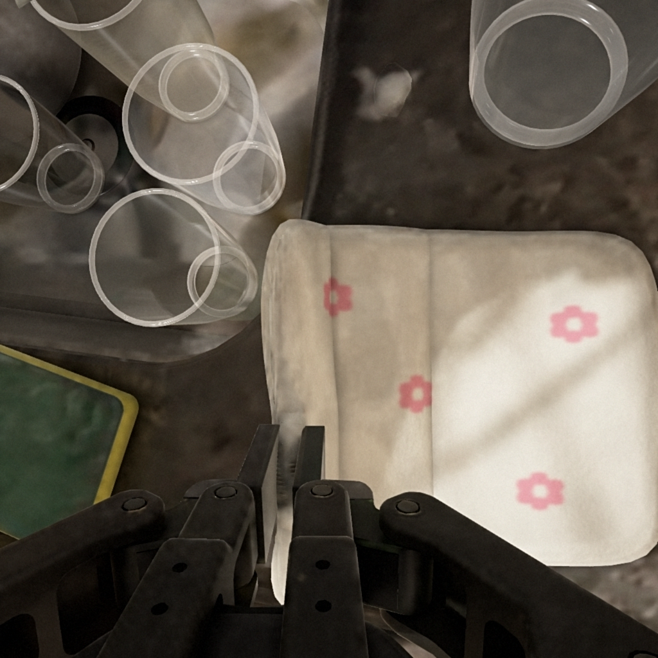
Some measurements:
<question>Quick check: how far is the glass at (x=140, y=248) from pixel (x=611, y=398)?
A: 0.29 m B: 0.18 m</question>
<answer>A</answer>
<question>Quick one: pixel (x=421, y=467) or the glass at (x=140, y=248), which is farther out from the camera?
A: pixel (x=421, y=467) B: the glass at (x=140, y=248)</question>
<answer>B</answer>
<question>0.14 m — is pixel (x=309, y=301) closer than that to the camera?
A: No B: Yes</question>
<answer>A</answer>
